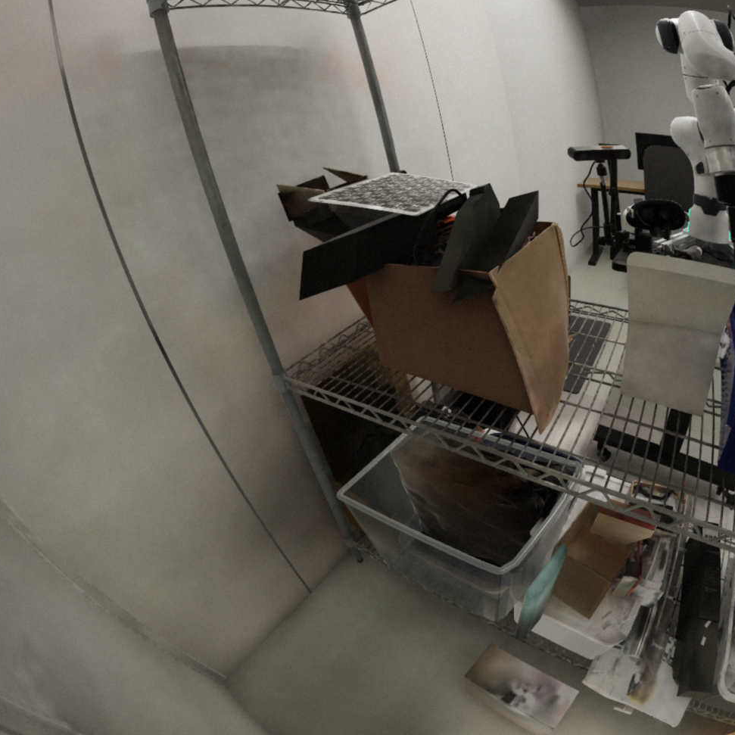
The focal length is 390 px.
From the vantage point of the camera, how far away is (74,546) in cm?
52.4

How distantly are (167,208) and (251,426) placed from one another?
0.492 m

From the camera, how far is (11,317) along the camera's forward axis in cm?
41.8

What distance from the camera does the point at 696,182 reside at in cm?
78.6

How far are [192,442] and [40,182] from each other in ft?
1.876

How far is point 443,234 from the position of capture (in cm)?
74.6

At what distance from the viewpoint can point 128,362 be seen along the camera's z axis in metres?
0.593

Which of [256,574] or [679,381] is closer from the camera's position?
[679,381]

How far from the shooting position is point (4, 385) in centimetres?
42.0

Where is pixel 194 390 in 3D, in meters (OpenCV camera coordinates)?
(-0.340, 0.041, 0.705)

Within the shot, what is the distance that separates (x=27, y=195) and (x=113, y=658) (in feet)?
2.486

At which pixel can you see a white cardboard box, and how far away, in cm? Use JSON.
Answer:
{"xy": [679, 322], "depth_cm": 38.7}

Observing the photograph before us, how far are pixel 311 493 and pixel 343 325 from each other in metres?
0.462

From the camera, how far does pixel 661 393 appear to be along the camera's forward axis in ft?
1.493

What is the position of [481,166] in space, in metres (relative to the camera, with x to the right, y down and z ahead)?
(0.467, -0.844, 1.421)

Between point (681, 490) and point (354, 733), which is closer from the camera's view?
point (681, 490)

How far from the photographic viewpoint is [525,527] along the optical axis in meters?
0.557
